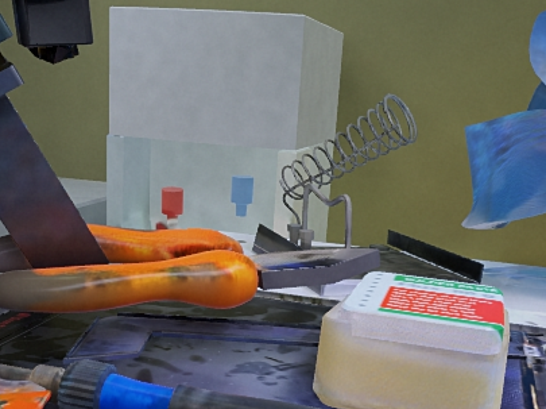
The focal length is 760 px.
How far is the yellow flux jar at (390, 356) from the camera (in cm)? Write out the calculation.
True span ≈ 5.5 cm
Opposite edges: (318, 347), (505, 372)
Apparent span = √((505 − 318)² + (372 − 347)²) = 189 px
Distance = focal length × true span / apparent span = 760 × 5.5 / 189 = 22.1 cm
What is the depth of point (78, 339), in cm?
27.2
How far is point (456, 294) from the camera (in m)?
0.25
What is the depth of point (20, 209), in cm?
26.4
